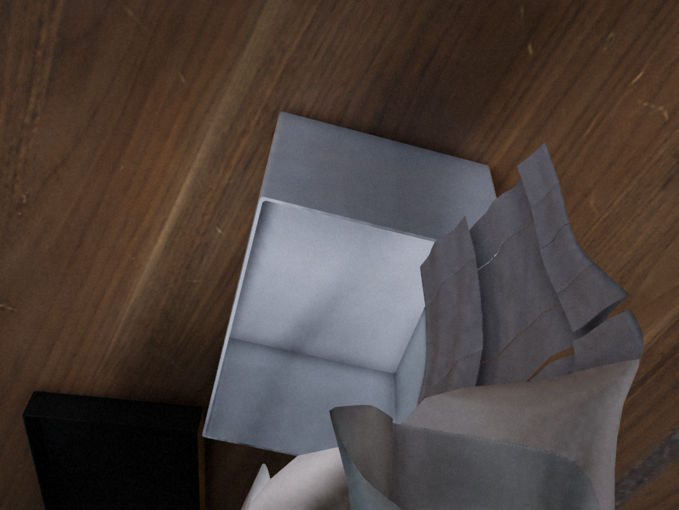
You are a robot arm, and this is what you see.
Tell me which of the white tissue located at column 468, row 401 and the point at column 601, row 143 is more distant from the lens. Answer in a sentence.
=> That would be the point at column 601, row 143.
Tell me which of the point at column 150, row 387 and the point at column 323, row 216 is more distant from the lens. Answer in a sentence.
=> That would be the point at column 150, row 387.
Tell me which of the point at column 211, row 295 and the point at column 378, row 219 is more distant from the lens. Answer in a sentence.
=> That would be the point at column 211, row 295.
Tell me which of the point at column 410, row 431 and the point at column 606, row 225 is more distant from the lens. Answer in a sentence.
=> That would be the point at column 606, row 225.
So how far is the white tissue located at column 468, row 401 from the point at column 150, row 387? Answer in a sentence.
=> I'd say 40.7 centimeters.
